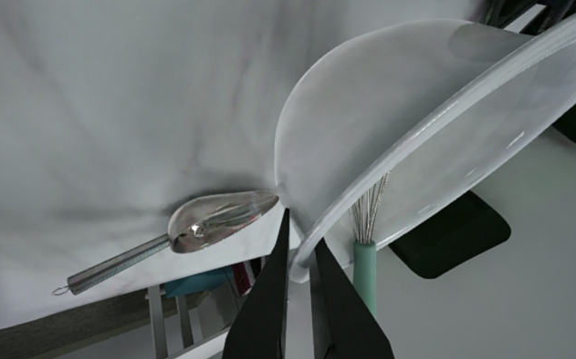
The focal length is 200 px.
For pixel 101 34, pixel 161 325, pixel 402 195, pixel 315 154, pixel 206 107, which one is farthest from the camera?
pixel 161 325

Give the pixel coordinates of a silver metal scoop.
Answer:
(230,211)

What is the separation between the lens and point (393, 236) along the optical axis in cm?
22.3

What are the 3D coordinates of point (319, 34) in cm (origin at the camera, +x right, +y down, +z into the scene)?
(3.1, -14.2, 19.7)

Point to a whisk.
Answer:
[369, 273]

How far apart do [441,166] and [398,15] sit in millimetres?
173

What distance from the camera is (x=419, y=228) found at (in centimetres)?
101.4

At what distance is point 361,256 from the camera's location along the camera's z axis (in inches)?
7.54

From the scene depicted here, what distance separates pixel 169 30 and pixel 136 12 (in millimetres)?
19

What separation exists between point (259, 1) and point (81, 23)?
4.63 inches

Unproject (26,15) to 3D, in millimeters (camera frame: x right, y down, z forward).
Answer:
(-146, -92, 114)

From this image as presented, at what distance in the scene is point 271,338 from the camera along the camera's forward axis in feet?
0.248

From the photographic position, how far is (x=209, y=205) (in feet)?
0.867

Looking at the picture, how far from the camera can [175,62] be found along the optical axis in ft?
0.528

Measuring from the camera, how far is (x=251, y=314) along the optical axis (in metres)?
0.082

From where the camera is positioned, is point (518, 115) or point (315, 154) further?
point (518, 115)

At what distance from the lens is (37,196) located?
0.187 m

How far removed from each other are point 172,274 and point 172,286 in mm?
1452

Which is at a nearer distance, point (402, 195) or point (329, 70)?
point (329, 70)
